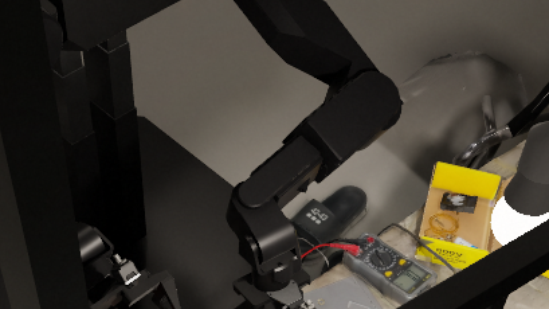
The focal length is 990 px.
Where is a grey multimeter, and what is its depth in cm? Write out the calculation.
Location: (402, 288)
Endpoints: (374, 287), (401, 254)
Span in the image = sqrt((401 - 374)^2 + (287 - 254)^2) = 43 px
Real span: about 7.0 cm
Distance from the camera = focal length * real span / span in the image = 990 * 7.0 / 43 = 161.2 cm
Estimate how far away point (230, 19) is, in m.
2.892
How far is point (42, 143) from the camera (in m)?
0.496
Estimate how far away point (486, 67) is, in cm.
281.1
